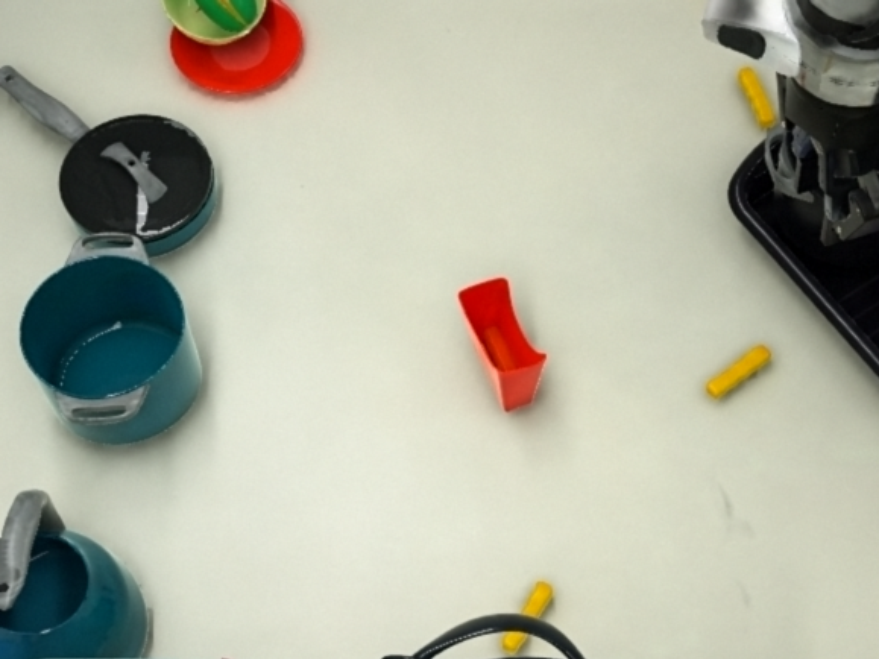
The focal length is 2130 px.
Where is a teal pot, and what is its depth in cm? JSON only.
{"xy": [111, 302], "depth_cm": 152.5}
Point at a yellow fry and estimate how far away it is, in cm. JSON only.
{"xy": [720, 386], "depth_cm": 149.4}
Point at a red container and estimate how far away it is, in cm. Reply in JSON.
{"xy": [510, 392], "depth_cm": 147.2}
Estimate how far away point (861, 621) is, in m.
1.425
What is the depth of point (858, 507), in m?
1.462
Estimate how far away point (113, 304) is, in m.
1.527
